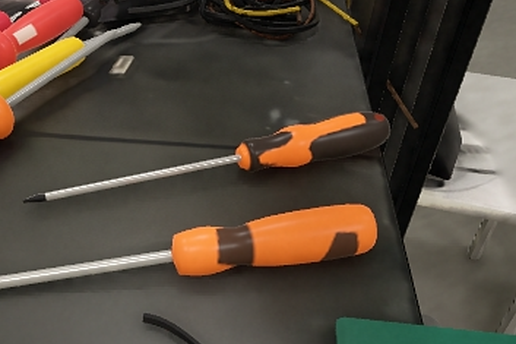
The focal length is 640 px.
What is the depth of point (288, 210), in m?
0.418
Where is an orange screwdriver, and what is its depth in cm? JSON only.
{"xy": [301, 142], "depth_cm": 43.2}
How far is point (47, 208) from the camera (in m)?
0.411
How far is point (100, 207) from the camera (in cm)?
41.4
